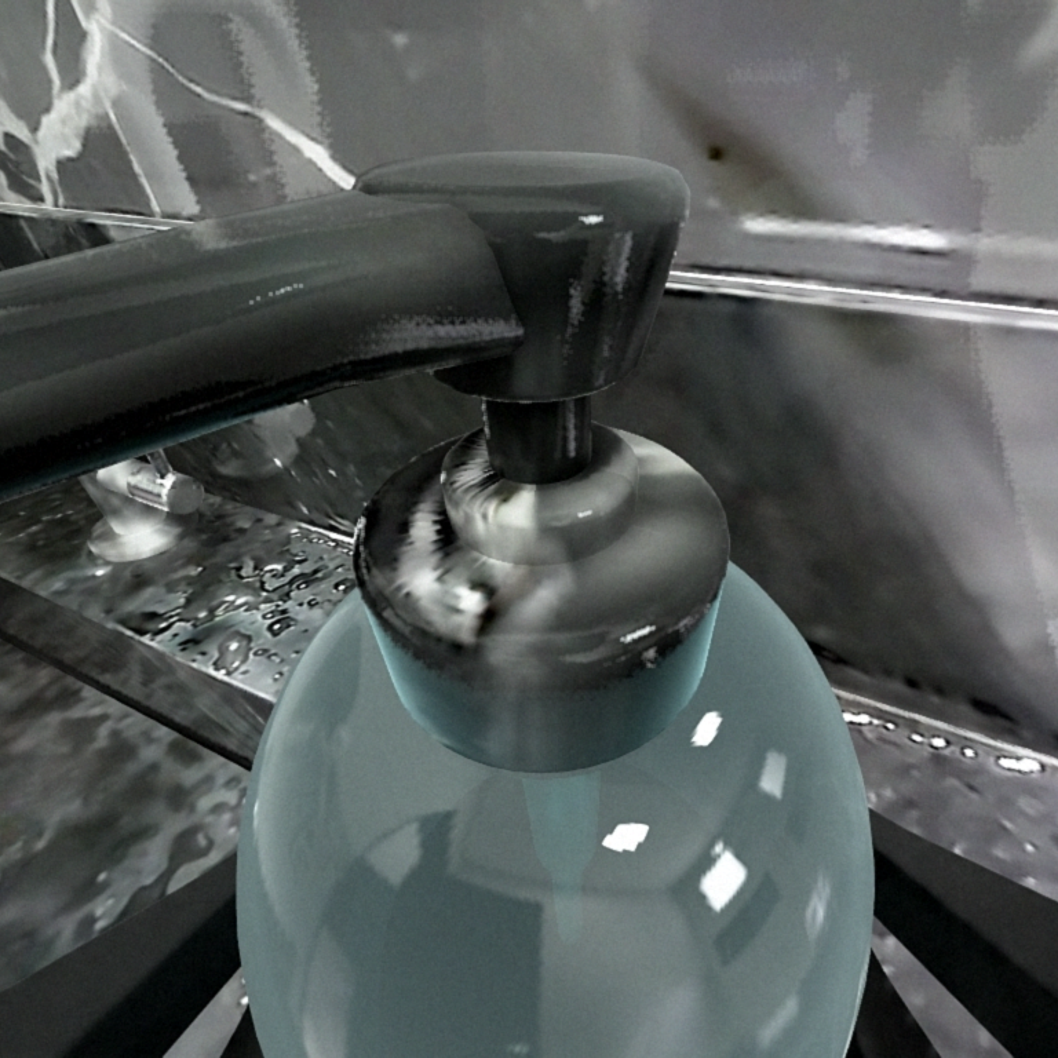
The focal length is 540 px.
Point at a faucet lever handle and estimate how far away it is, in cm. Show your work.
Position in the image: (153, 485)
Opposite edges: (140, 467), (192, 511)
Size in the image = sqrt((192 - 140)**2 + (511 - 467)**2) = 68 px
Real size ~ 3.1 cm
Distance = focal length * real size / size in the image = 540 * 3.1 / 68 = 24.6 cm
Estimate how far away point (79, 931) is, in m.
0.249
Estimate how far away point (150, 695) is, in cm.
30.3
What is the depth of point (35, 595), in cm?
27.1
